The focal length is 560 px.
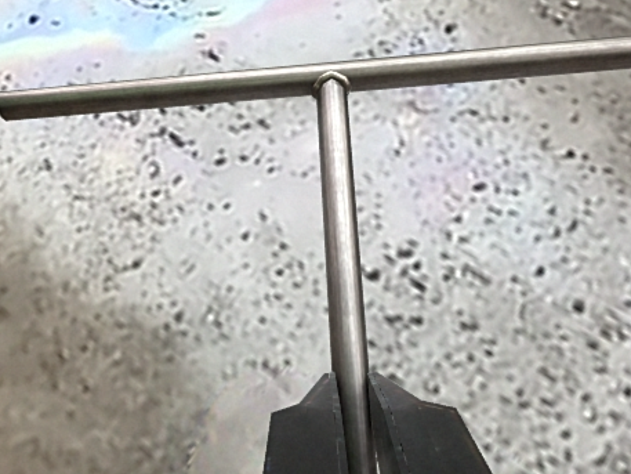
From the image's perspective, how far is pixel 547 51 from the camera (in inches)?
6.59

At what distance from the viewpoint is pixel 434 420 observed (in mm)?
93

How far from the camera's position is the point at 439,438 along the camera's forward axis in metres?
0.087

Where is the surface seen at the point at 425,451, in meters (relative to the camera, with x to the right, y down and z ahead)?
(0.016, 0.033, 0.084)

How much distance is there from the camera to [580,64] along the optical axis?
0.169m

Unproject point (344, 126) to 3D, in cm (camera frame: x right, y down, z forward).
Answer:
(0.7, -2.9, 15.9)

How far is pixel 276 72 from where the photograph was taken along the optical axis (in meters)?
0.167

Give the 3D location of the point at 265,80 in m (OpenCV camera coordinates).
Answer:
(-0.015, -0.043, 0.167)

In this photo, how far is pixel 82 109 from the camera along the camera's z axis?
168mm

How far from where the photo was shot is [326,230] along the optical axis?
0.478ft

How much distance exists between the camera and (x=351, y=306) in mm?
134

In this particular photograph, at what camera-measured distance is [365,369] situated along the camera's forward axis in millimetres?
128
